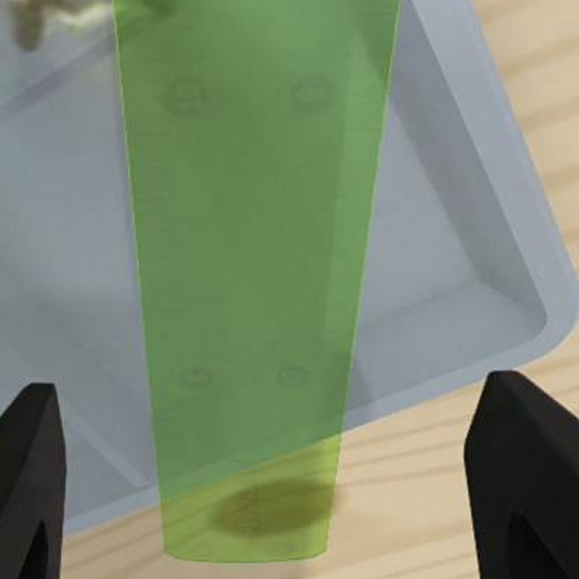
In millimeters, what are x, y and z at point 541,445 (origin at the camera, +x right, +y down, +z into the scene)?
(23, 14, 79)

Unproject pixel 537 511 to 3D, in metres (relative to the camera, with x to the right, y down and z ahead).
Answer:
(0.023, 0.021, 0.080)

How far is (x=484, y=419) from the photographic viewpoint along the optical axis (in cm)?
9.5

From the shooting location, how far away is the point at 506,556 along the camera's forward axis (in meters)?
0.087

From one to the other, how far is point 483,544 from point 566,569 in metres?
0.020

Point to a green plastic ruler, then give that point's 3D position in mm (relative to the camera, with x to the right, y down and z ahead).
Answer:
(206, 32), at (-10, -31, 103)

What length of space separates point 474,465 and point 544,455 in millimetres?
20

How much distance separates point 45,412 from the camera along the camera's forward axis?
8.5 cm

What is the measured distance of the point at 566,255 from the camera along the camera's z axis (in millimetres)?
132

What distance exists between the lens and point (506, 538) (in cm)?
8.8

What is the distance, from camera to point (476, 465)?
97 millimetres

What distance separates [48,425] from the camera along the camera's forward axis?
8.7 centimetres

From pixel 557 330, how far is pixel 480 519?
0.053 meters

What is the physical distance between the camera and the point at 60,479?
0.094 metres
